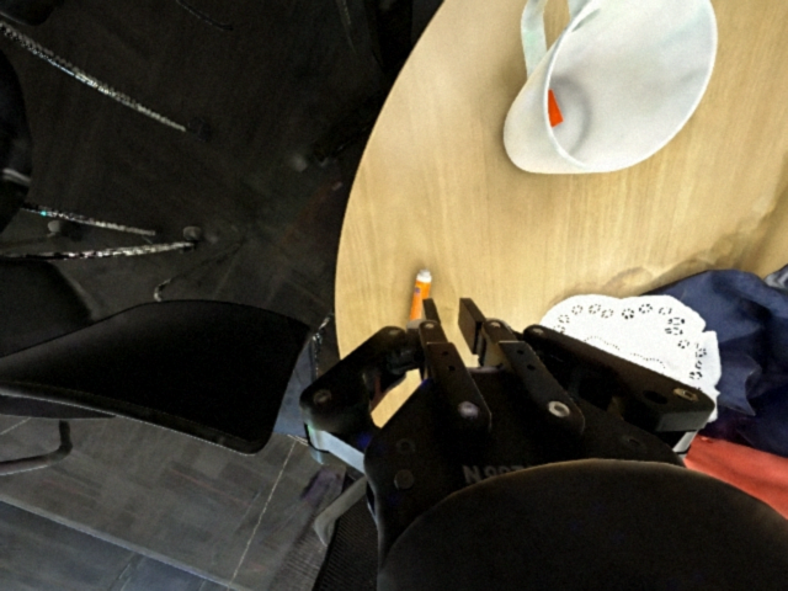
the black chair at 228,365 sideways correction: Left by 29.6 cm
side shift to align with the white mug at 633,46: Right by 12.5 cm
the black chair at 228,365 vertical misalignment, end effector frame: Down by 16.6 cm
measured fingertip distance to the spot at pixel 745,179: 33.7 cm
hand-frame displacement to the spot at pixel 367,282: Left by 6.9 cm, then down by 1.7 cm, then forward by 11.2 cm
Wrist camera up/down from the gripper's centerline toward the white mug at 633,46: Up
